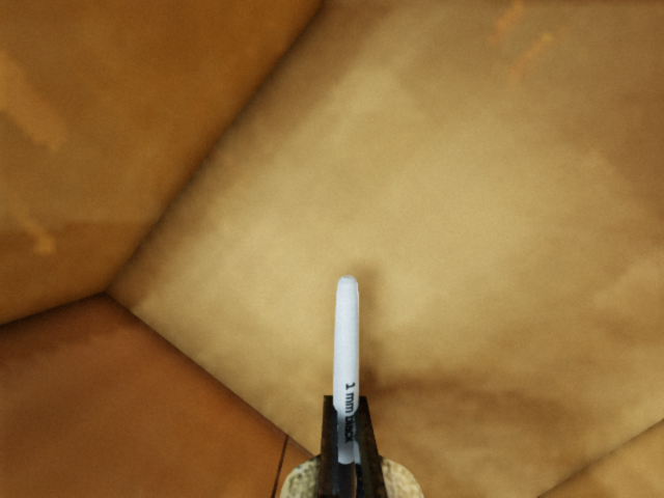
The marker located at (347, 284) sits 77 millimetres from the camera.
From where the picture was taken, the surface at (142, 332) is about 115 millimetres away.
The marker located at (347, 284) and the surface at (637, 156) sit about 157 millimetres from each other.
